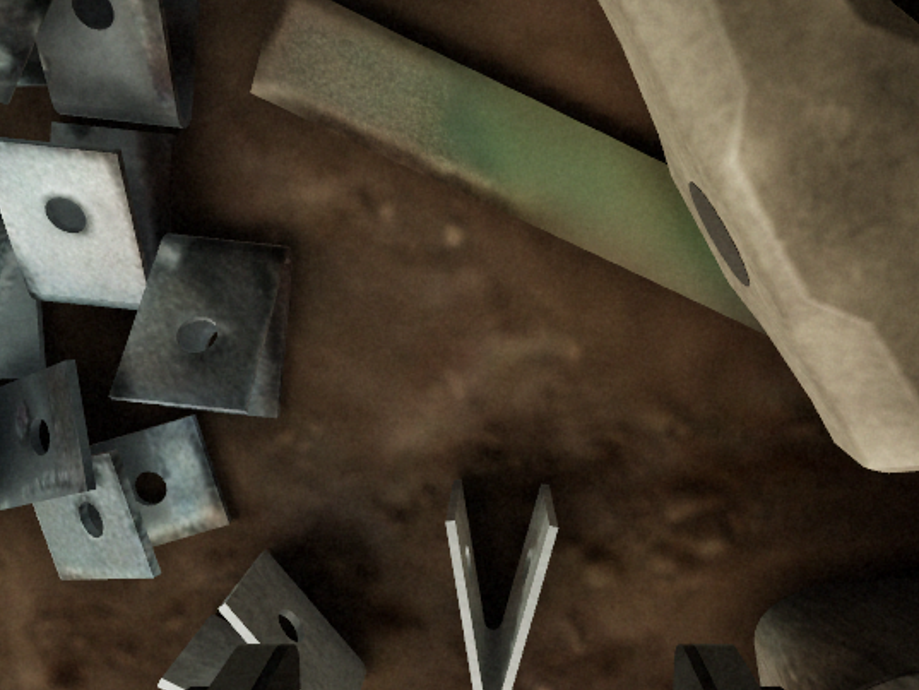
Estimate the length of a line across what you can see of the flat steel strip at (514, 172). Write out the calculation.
True size ≈ 2.6 cm
Edge pixels: (497, 208), (547, 106)
Size in the image = √((547 − 497)² + (208 − 106)²) = 114 px
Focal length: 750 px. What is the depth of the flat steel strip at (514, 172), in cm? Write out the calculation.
Depth = focal length × true size ÷ size in the image = 750 × 2.6 ÷ 114 = 17.1 cm
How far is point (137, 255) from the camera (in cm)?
16.7
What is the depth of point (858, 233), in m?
0.132
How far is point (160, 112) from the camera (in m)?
0.171
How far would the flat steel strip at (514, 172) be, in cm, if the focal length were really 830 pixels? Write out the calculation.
Depth = focal length × true size ÷ size in the image = 830 × 2.6 ÷ 114 = 18.9 cm
